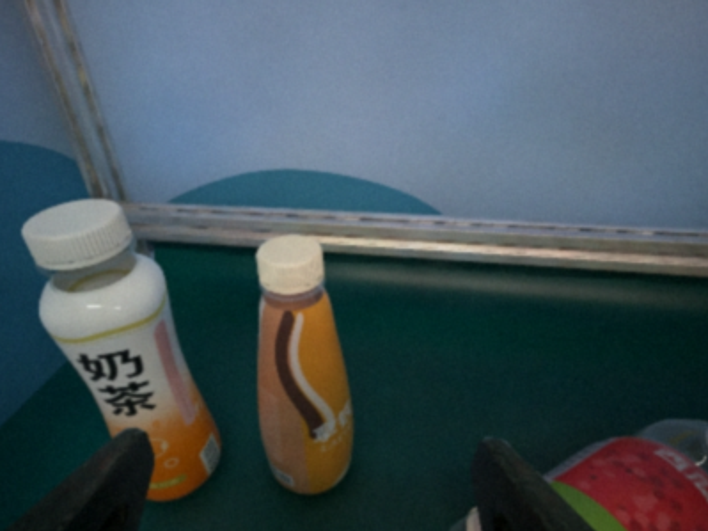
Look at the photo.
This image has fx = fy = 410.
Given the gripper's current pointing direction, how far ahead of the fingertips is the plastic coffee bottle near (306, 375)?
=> Still 8.4 cm.
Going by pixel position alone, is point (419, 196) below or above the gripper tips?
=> In the frame, point (419, 196) is above the gripper tips.
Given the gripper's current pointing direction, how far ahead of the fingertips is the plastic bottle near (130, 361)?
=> Still 8.1 cm.
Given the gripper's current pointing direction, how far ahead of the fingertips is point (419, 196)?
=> Still 32.1 cm.
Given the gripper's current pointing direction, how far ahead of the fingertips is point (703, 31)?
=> Still 28.2 cm.
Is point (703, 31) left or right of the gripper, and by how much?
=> That's 27.1 cm right.
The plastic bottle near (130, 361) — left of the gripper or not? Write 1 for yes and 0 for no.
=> 1
